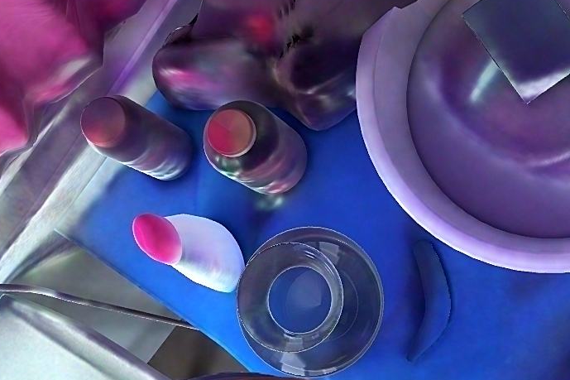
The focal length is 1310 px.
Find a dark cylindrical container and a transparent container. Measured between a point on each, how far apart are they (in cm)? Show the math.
Dark cylindrical container: pixel (119, 126), depth ≈ 129.6 cm
Transparent container: pixel (337, 302), depth ≈ 128.5 cm
Offset across the image ≈ 27.7 cm
Depth offset = 129.6 - 128.5 = 1.1 cm
Total distance = √(offset across the image² + depth offset²) = √(27.7² + 1.1²) = 27.7 cm
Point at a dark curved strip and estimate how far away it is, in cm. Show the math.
Position in the image: (428, 269)
Edge pixels: (427, 348), (432, 248)
Size in pixels = √((432 - 427)² + (348 - 248)²) = 100 px
Real size ≈ 10.7 cm
Distance from the camera = focal length · real size / size in pixels = 1310 · 10.7 / 100 = 140.2 cm
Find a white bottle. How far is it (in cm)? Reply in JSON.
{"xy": [220, 249], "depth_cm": 137.8}
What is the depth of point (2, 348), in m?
1.493
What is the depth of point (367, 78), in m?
1.322
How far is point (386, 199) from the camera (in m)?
1.434
